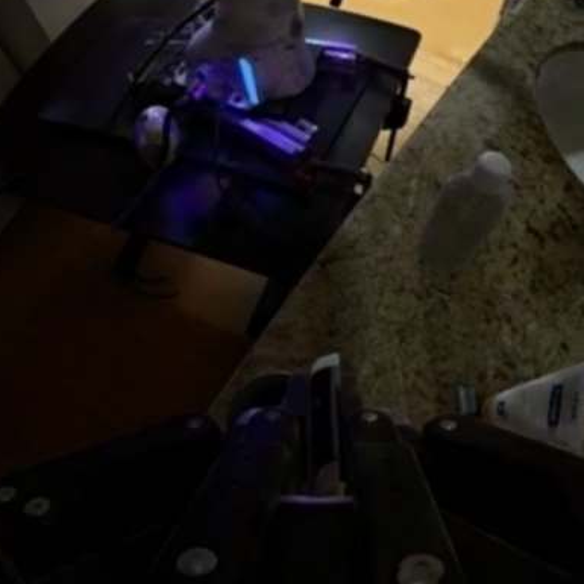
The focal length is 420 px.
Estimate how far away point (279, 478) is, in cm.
6.7
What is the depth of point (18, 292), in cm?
133.3
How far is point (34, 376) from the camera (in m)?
1.248
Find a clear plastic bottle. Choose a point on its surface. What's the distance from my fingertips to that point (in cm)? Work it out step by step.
Where the fingertips would meet: pixel (324, 398), depth ≈ 14.5 cm
Clear plastic bottle: pixel (446, 222), depth ≈ 33.8 cm
Ahead = object depth − fingertip depth = 33.8 − 14.5 = 19.3 cm
Right of the fingertips ≈ 10.1 cm
Down from the fingertips ≈ -10.9 cm
Straight-line distance = √(ahead² + right² + down²) = √(19.3² + 10.1² + (-10.9)²) = 24.4 cm
